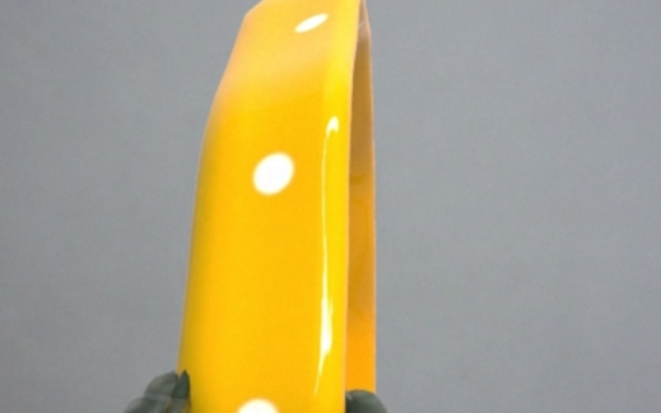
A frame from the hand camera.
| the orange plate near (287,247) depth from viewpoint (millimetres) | 138 |
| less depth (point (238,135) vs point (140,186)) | point (238,135) |
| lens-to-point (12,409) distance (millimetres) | 737 |
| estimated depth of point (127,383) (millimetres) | 732 |
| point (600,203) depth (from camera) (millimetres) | 687 |
